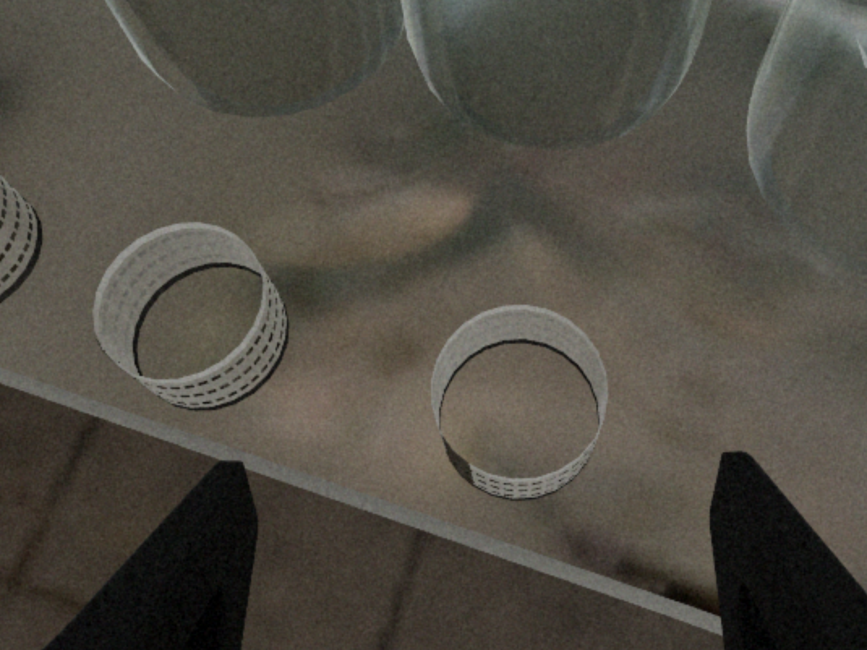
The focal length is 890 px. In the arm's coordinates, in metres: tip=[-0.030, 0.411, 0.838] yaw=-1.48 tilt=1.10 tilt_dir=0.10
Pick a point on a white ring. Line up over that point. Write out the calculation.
White ring: pixel (480, 328)
Where the gripper would land: (512, 648)
Error right in the image ~ -0.003 m
Error up in the image ~ 0.038 m
Image right, in the arm's axes = (cos(yaw), sin(yaw)) = (cos(-1.48), sin(-1.48)) = (0.091, -0.996)
Image up, in the arm's axes = (-sin(yaw), cos(yaw)) = (0.996, 0.091)
Move = error right * image right + error up * image up = -0.003 * (0.091, -0.996) + 0.038 * (0.996, 0.091) = (0.038, 0.006) m
Goal = tip + move = (-0.030, 0.411) + (0.038, 0.006) = (0.008, 0.417) m
Length of the move = sqrt(0.038**2 + 0.006**2) = 0.038 m
Lined up before moving (within 0.02 m)? 0.038 >= 0.02, so no
